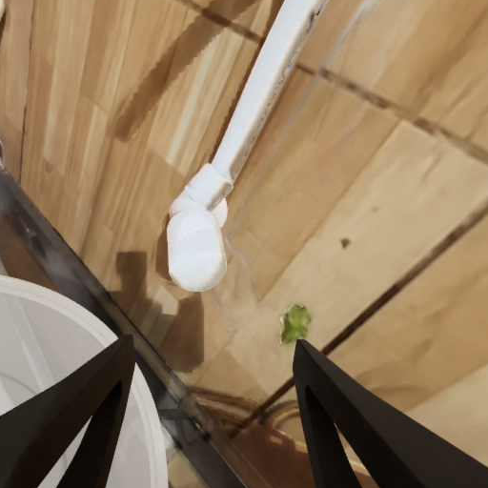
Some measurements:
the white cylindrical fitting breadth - 0.034 m.
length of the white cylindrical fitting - 0.054 m.
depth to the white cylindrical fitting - 0.166 m.
